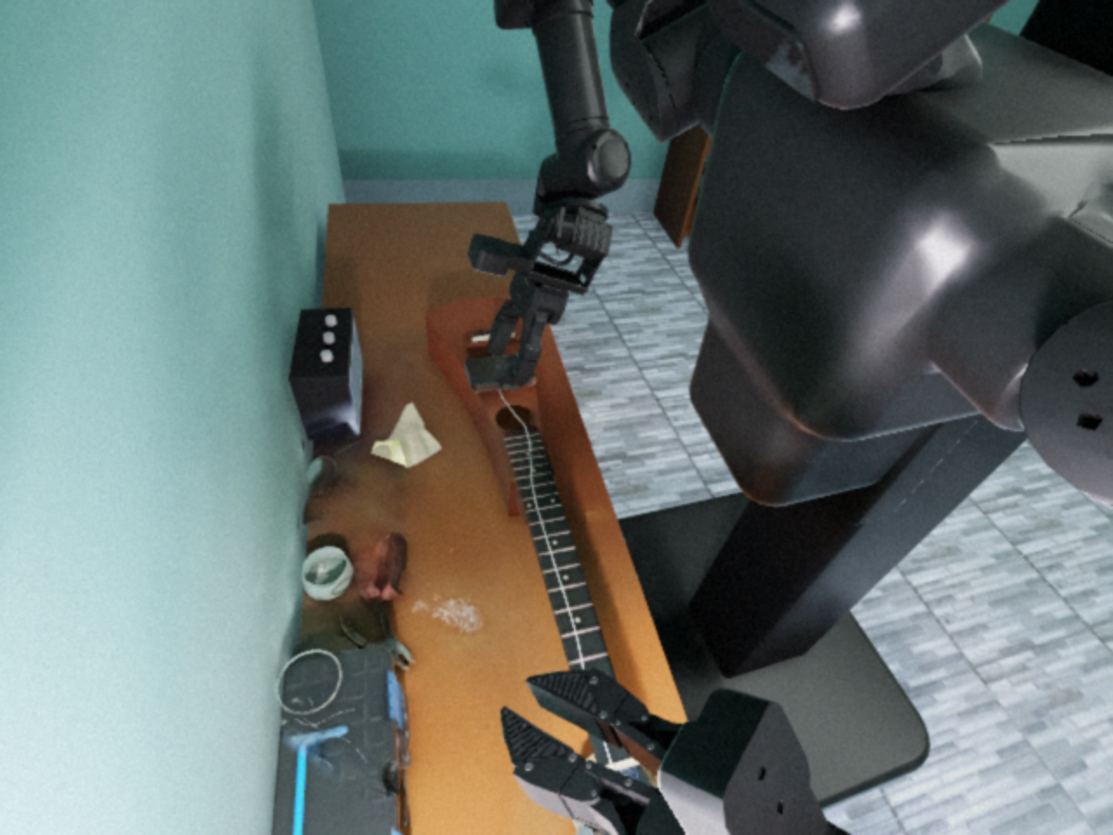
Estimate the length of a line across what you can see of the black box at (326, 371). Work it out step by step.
Actual size ≈ 21.0 cm
Opposite edges: (326, 308), (326, 440)
Size in the image = 440 − 308 = 132 px
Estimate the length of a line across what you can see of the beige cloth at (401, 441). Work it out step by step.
Actual size ≈ 8.9 cm
Opposite edges: (380, 455), (425, 426)
Size in the image = √((425 − 380)² + (455 − 426)²) = 54 px
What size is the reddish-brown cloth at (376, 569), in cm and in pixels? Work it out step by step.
Actual size ≈ 6.8 cm
Opposite edges: (355, 576), (406, 561)
Size in the image = √((406 − 355)² + (576 − 561)²) = 53 px
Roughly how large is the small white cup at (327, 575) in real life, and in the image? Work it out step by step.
Actual size ≈ 6.7 cm
Opposite edges: (319, 549), (335, 598)
Size in the image = √((335 − 319)² + (598 − 549)²) = 52 px
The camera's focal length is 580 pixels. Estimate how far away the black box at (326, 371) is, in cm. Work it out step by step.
Depth = focal length × actual size ÷ size in the image = 580 × 21.0 ÷ 132 = 92.3 cm
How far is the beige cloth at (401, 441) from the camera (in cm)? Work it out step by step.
Depth = focal length × actual size ÷ size in the image = 580 × 8.9 ÷ 54 = 95.6 cm
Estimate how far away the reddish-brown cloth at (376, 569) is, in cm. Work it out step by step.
Depth = focal length × actual size ÷ size in the image = 580 × 6.8 ÷ 53 = 74.4 cm
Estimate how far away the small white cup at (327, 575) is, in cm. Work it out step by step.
Depth = focal length × actual size ÷ size in the image = 580 × 6.7 ÷ 52 = 74.7 cm
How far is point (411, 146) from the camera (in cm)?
240.4
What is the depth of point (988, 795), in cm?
123.5
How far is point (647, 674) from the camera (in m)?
0.728
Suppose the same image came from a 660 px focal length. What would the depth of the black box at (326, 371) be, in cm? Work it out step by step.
Depth = focal length × actual size ÷ size in the image = 660 × 21.0 ÷ 132 = 105.0 cm
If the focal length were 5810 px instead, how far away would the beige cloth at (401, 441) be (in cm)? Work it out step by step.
Depth = focal length × actual size ÷ size in the image = 5810 × 8.9 ÷ 54 = 957.6 cm
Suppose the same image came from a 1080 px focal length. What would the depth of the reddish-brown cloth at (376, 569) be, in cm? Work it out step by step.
Depth = focal length × actual size ÷ size in the image = 1080 × 6.8 ÷ 53 = 138.6 cm
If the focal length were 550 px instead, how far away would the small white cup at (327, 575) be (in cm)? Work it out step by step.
Depth = focal length × actual size ÷ size in the image = 550 × 6.7 ÷ 52 = 70.9 cm
